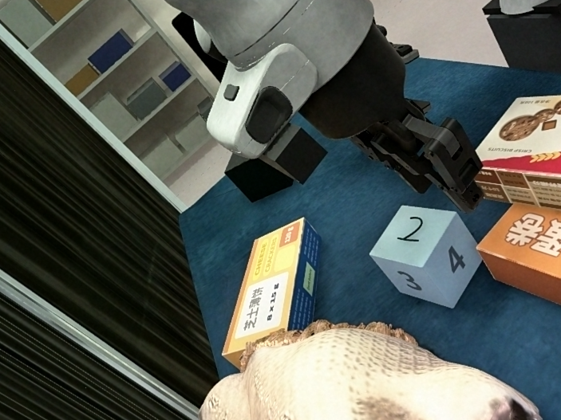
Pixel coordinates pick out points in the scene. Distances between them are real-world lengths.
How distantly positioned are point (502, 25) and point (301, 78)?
2.381 ft

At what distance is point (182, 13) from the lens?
2.01 meters

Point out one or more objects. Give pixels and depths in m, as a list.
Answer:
- light blue number cube (403,252): 0.467 m

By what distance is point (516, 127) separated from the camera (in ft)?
1.47

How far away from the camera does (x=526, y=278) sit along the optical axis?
1.357ft

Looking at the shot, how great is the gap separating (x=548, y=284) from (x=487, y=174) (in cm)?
11.1

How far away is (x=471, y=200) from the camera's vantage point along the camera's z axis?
35.8cm

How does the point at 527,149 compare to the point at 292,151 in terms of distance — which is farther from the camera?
the point at 527,149

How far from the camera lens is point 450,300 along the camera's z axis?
1.530 ft

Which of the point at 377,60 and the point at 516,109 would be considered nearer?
the point at 377,60

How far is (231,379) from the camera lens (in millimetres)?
483

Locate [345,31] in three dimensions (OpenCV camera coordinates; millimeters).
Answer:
(37, -101, 266)

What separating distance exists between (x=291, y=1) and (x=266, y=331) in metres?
0.39

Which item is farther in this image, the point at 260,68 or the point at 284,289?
the point at 284,289

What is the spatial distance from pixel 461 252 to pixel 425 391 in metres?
0.17

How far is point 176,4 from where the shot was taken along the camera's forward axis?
26.0cm

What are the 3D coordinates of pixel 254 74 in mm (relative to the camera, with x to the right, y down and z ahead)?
(-15, -79, 273)

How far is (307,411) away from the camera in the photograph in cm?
33.0
